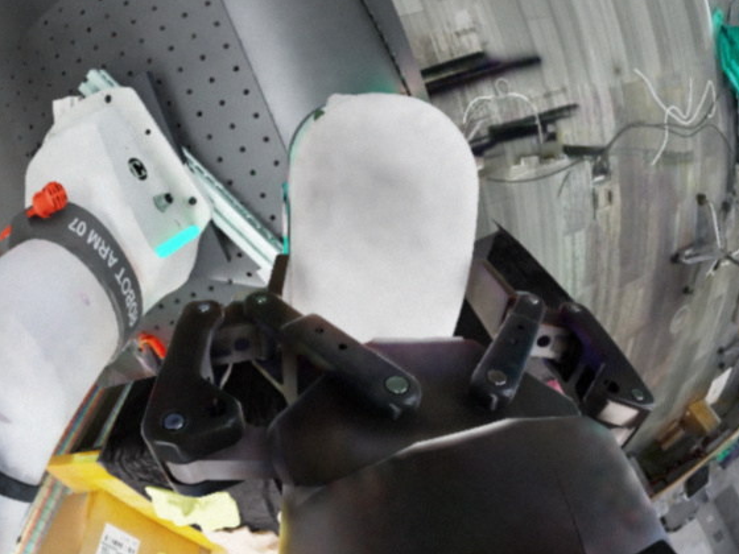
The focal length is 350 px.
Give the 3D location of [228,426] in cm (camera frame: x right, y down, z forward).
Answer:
(-2.9, 3.3, 6.7)

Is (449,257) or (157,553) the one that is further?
(157,553)

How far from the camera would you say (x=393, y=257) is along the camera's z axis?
14.8 centimetres

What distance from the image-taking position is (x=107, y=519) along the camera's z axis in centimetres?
50.9

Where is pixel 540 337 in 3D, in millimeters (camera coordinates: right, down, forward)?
(67, 23, 126)

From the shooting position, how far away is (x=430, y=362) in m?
0.095

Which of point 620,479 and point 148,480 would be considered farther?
point 148,480

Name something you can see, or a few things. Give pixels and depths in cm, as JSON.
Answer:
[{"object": "yellow-green towel", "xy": [213, 504], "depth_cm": 51.5}]

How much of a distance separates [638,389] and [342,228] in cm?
12.1

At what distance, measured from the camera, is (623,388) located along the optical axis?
0.083 metres

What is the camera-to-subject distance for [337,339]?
90 mm

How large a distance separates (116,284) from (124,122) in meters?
0.161

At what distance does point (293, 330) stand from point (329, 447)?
0.116ft

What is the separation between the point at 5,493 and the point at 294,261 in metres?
0.204

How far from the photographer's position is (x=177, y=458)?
6.1cm

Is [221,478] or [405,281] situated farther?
[405,281]

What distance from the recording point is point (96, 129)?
0.197 m

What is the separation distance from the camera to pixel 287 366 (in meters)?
0.100
